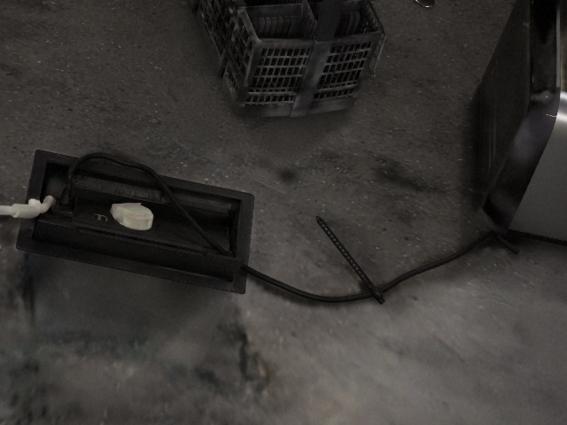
What distance is the black power cable at x=376, y=290 from the camera at? Give it in centimetres. 205 centimetres
what is distance of the black outlet box at x=211, y=261 to the camera
Give it in centimetres. 196 centimetres
the depth at the white power cable at x=34, y=212? Give it in centimetres. 200 centimetres
Estimate how far from the lens the dark grey cutlery basket at x=326, y=34 is. Give it in centimetres. 211 centimetres
How far is point x=337, y=161 to the white power cable at x=34, y=212? Give it in centimetres. 35 centimetres
How far is point x=46, y=92 from where the picture was taken? Give it in centimetres. 215 centimetres
I need to know: is point x=97, y=139 over 100 centimetres from the camera? yes
Tell me the distance from the viewpoint to point x=208, y=322. Give it in centimetres. 199 centimetres
